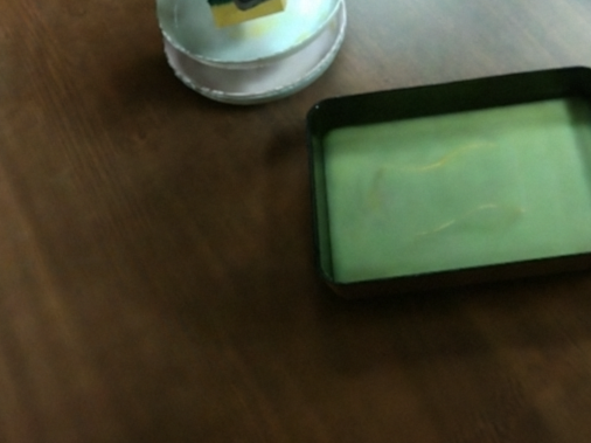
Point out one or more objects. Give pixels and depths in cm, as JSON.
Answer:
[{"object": "black tray", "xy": [473, 199], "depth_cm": 66.8}, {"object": "plate", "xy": [303, 84], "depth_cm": 75.1}]

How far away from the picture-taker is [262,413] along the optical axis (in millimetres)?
619

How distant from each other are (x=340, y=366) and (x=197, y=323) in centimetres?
12.5

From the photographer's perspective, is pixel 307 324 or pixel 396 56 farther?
pixel 396 56

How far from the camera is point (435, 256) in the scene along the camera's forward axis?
64.7cm

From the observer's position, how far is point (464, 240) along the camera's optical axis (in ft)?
2.13

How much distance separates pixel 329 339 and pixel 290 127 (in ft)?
0.71

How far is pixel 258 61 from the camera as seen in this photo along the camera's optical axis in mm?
710

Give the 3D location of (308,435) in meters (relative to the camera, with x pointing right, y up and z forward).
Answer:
(0.011, -0.159, 0.604)

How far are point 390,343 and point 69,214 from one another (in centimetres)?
31.9

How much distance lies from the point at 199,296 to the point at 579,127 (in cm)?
36.4

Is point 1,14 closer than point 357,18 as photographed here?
No

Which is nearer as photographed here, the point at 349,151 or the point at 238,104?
the point at 349,151

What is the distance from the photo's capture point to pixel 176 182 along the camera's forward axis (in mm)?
740

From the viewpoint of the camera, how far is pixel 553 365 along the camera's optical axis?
59.5 centimetres

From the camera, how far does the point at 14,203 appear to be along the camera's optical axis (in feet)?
2.49

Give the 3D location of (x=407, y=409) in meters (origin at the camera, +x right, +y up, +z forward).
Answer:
(0.085, -0.141, 0.600)

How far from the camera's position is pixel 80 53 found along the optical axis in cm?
84.4
